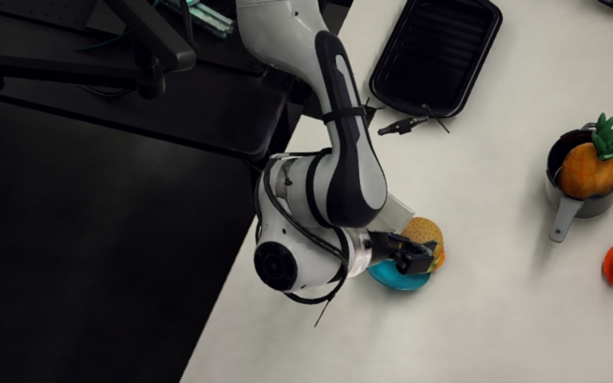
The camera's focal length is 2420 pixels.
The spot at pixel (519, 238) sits 11.8 ft from the camera.
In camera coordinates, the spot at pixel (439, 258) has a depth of 11.7 ft.
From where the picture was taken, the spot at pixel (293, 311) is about 11.6 ft away.
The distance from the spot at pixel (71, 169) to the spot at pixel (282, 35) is 5.0 ft.
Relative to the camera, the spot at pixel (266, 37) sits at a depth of 10.5 ft.
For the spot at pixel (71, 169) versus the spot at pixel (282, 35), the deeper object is the spot at pixel (71, 169).
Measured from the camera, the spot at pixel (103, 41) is 12.6 ft away.
